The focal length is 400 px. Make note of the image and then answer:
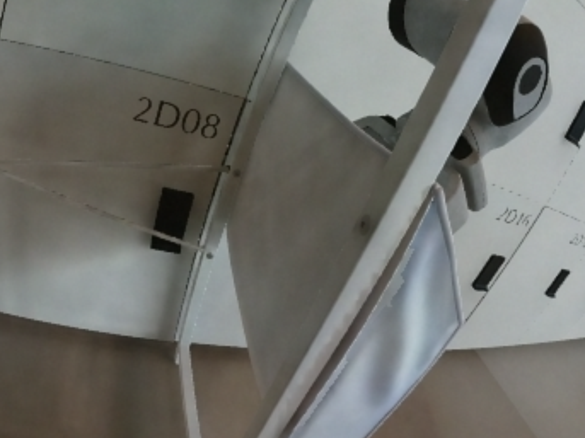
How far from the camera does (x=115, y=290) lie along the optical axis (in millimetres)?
674

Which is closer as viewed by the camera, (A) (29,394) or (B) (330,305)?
(B) (330,305)

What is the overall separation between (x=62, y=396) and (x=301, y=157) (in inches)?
23.79

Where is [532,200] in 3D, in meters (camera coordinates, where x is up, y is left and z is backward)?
(0.044, -0.565, -0.815)

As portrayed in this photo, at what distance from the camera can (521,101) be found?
12.04 inches

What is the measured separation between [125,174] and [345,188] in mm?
405

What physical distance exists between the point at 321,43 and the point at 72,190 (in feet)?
1.425

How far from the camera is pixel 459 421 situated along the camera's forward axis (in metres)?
0.857

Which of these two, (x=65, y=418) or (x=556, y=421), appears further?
(x=556, y=421)

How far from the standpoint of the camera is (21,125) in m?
0.480

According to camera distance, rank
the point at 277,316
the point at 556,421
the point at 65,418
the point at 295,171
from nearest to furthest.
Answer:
the point at 277,316 < the point at 295,171 < the point at 65,418 < the point at 556,421

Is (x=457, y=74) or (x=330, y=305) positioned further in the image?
(x=330, y=305)

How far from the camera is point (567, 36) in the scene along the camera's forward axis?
59.1 centimetres

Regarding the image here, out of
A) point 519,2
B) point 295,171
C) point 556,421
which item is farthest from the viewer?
point 556,421

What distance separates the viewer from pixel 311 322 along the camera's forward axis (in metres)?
0.252

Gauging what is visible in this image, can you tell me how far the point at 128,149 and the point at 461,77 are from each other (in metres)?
0.496

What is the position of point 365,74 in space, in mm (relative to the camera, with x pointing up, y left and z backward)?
(220, -108, -567)

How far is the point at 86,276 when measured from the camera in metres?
0.644

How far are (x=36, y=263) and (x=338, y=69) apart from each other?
60.3cm

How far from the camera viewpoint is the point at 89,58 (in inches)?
18.16

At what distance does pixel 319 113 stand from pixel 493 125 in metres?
0.171

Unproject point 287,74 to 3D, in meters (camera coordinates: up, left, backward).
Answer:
(0.184, 0.009, -0.482)

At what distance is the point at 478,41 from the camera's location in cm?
15.9
